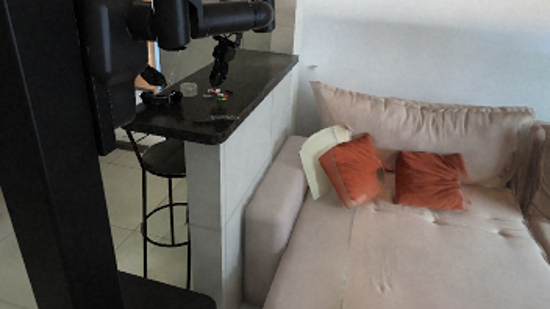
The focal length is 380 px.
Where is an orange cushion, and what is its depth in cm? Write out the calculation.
Location: (435, 189)
Edge pixels: (395, 181), (460, 181)
Size in the image = 460 - 395 = 65 px
Physical size: about 36.0 cm
Depth = focal length * physical size / size in the image = 380 * 36.0 / 65 = 210.5 cm
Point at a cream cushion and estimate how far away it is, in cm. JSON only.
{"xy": [308, 161], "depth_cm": 208.5}
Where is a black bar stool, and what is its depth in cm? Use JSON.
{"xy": [166, 156], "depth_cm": 172.7}
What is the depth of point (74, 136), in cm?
90.3
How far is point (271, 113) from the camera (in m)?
2.012
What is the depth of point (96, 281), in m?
1.074
